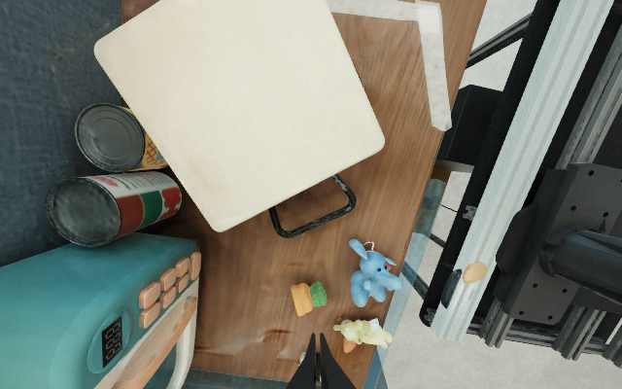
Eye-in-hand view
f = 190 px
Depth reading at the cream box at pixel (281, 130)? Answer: Approx. 0.131 meters
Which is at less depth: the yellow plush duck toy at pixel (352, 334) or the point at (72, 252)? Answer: The point at (72, 252)
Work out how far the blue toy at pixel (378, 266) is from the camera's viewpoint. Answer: Approx. 0.231 meters
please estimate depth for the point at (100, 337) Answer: Approx. 0.128 meters
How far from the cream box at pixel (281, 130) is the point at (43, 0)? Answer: Approx. 0.223 meters
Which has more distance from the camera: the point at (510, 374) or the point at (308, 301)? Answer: The point at (510, 374)
